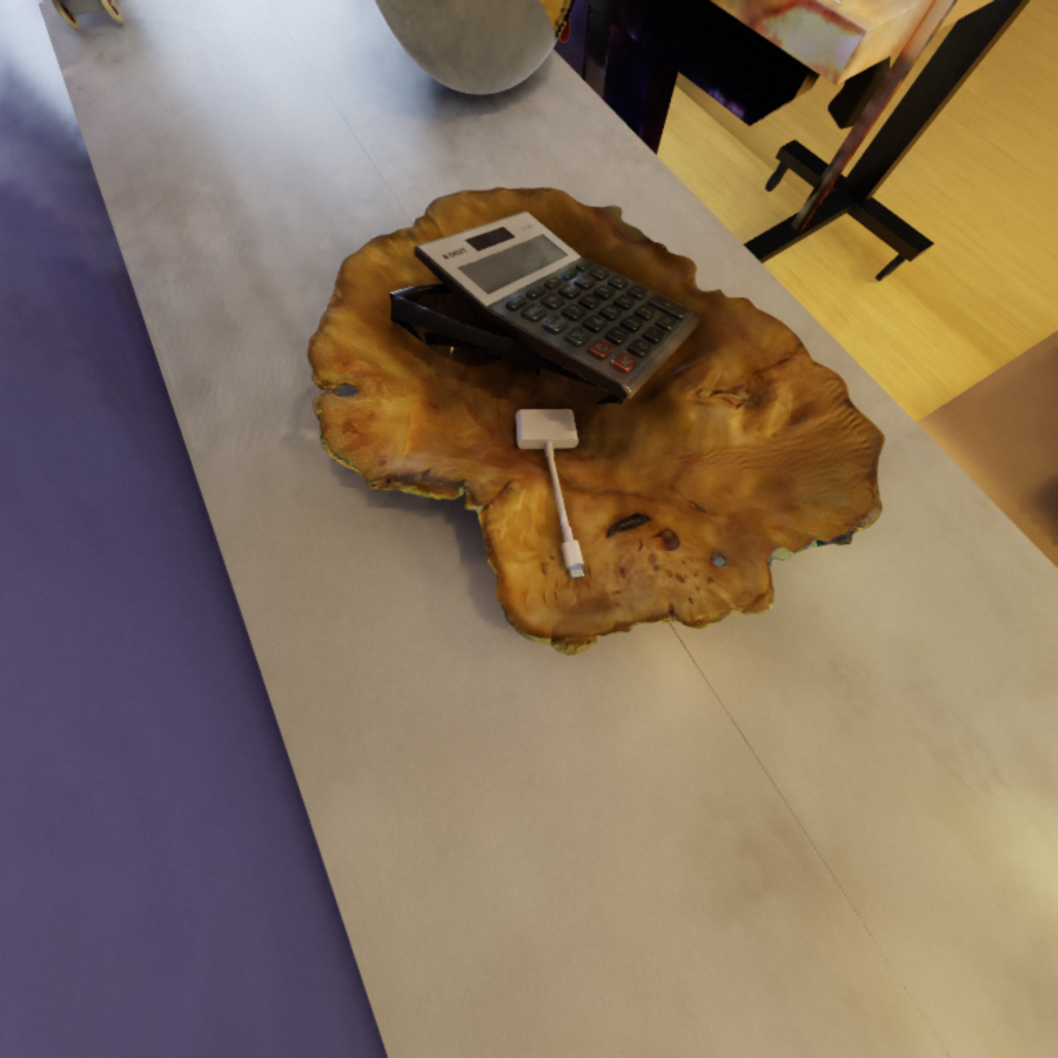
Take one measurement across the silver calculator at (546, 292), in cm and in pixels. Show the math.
Physical span ≈ 14.0 cm
Opposite edges: (450, 235), (663, 362)
Span in the image = √((663 − 450)² + (362 − 235)²) = 248 px
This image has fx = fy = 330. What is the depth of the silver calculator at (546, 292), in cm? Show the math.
Depth = focal length × physical span / span in the image = 330 × 14.0 / 248 = 18.6 cm
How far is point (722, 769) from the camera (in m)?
0.176
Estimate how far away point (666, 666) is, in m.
0.189
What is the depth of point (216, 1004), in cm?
11.9
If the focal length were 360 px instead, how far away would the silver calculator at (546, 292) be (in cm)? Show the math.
Depth = focal length × physical span / span in the image = 360 × 14.0 / 248 = 20.3 cm
